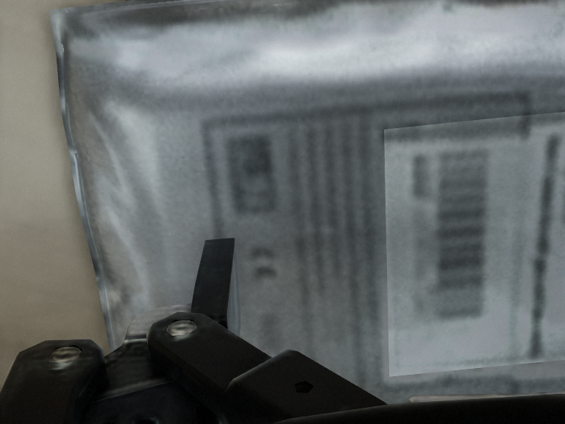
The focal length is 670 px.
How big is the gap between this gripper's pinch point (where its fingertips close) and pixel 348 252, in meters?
0.018

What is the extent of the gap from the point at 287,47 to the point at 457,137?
0.049 meters

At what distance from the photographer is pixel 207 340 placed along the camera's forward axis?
0.107 metres

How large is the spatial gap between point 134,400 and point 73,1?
0.354 feet

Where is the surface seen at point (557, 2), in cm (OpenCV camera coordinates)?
(6.8, -5.2, 16.6)

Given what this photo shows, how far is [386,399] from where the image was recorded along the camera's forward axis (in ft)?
0.654

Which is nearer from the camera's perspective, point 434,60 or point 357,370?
point 434,60

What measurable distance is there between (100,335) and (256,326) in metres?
0.050

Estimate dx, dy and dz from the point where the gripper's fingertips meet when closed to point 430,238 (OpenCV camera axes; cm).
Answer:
(0.8, -0.1, 1.0)

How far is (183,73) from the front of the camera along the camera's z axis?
16.5 cm

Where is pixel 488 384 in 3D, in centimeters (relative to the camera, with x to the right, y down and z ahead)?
(6.1, 5.1, 19.9)

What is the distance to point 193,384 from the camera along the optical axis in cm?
10.0

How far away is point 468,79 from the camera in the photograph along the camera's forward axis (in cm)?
16.6

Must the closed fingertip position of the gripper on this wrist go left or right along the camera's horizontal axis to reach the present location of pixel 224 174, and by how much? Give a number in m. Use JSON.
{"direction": "left", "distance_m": 0.047}

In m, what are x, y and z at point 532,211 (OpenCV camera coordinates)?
(0.067, 0.000, 0.178)

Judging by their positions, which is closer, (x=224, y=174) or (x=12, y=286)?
(x=224, y=174)

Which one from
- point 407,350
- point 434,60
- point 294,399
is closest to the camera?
point 294,399

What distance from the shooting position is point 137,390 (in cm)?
10.6

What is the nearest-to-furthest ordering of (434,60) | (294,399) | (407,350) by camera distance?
(294,399)
(434,60)
(407,350)

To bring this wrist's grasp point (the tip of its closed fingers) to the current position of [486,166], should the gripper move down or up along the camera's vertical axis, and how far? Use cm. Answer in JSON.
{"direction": "up", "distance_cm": 2.0}

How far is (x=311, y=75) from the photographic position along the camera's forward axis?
165mm

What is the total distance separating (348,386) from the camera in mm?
88

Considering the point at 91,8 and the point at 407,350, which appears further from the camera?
the point at 407,350

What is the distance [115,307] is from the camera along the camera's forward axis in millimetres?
193

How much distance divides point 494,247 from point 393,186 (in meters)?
0.034

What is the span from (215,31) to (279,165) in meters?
0.037

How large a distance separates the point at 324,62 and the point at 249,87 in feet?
0.063
